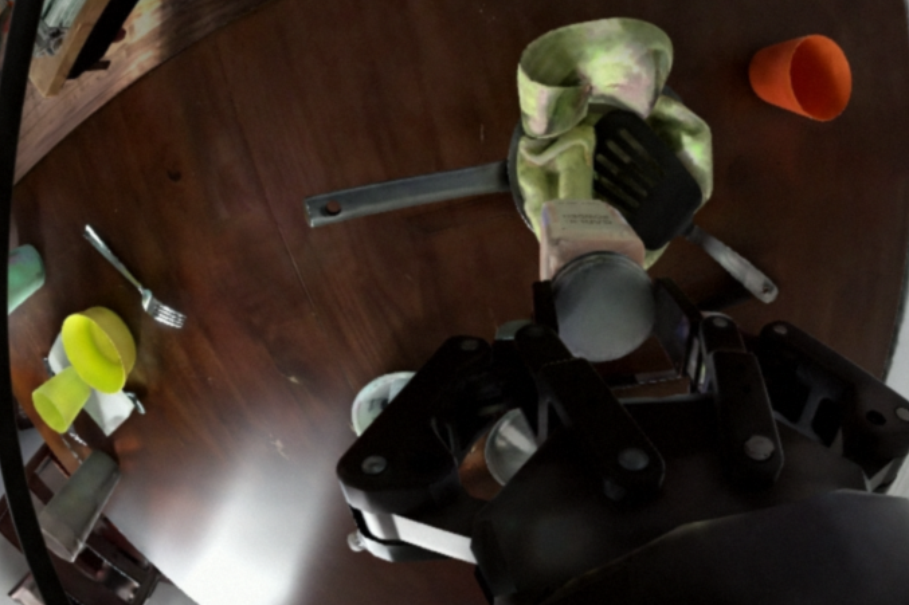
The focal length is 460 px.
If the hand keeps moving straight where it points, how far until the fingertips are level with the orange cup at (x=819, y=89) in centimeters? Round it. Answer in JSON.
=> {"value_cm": 23}
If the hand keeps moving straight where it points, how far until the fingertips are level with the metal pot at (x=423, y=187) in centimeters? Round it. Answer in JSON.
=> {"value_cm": 16}
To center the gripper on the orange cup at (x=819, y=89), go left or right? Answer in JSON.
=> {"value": "right"}
